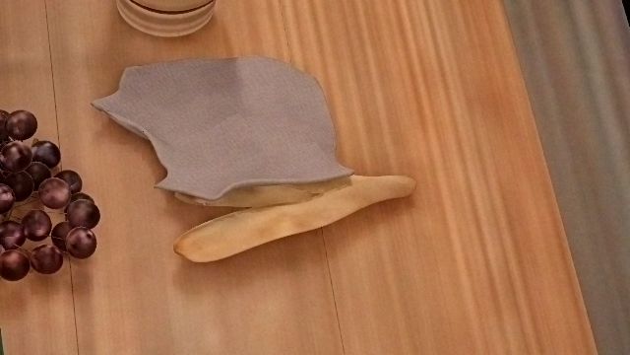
Query: Estimate depth: the grey cloth @ 229,107. (in feet)
Result: 5.0 feet
Query: Please tell me the depth of the dark red grapes @ 24,126 as seen from the camera. (in feet)
Result: 4.8 feet
Query: Checking: how far is the grey cloth @ 229,107 from the dark red grapes @ 24,126, in feet?
Result: 0.5 feet
